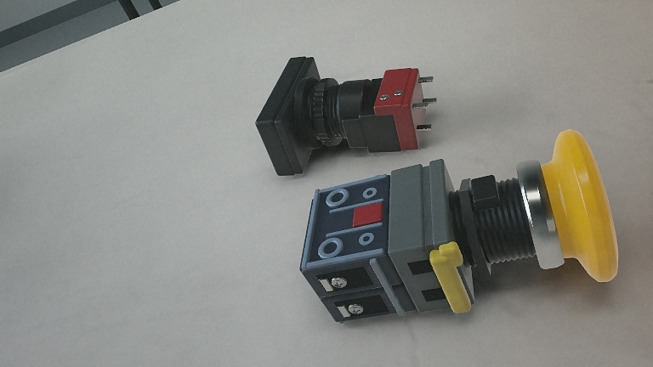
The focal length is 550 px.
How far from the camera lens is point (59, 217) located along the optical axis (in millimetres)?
260

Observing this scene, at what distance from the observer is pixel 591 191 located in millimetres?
122

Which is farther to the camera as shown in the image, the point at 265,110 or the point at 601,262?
the point at 265,110

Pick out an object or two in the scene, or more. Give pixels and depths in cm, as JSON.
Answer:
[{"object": "black switch", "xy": [303, 123], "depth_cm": 21.2}, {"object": "push button switch", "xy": [360, 251], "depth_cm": 14.3}]

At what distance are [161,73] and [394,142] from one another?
0.200m

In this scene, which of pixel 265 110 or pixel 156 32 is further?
pixel 156 32

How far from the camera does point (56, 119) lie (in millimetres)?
351

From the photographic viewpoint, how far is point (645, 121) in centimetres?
18.2

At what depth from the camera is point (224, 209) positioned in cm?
22.2

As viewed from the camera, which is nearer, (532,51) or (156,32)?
(532,51)

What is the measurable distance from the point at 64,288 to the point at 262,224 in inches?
3.34

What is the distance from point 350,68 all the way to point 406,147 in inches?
3.18

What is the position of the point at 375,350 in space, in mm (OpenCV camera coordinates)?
(14, 46, 152)

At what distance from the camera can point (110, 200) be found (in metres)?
0.256

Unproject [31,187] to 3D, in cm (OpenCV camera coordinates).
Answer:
(-15.7, 0.2, 29.2)

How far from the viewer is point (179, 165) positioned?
0.850ft

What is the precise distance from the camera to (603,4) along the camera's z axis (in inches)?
9.53
